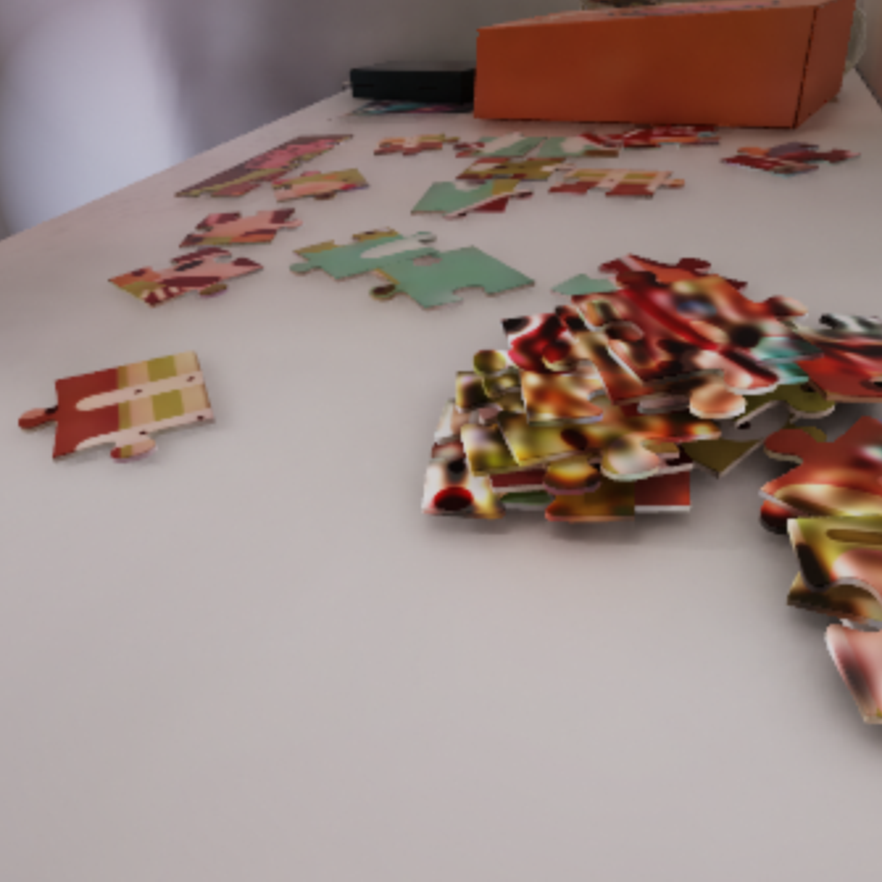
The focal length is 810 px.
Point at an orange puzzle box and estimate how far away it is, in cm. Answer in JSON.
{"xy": [533, 72], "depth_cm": 54.9}
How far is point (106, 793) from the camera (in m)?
0.131
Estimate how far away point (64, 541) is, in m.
0.192
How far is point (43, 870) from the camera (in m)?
0.121
